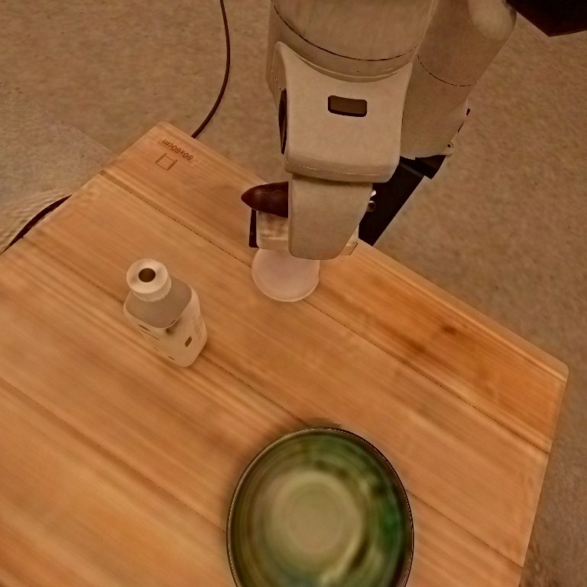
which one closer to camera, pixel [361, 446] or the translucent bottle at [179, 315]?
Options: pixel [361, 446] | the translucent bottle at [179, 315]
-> the translucent bottle at [179, 315]
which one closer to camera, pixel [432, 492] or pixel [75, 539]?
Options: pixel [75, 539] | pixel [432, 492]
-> pixel [75, 539]
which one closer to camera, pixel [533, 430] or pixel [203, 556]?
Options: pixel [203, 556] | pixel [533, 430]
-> pixel [203, 556]
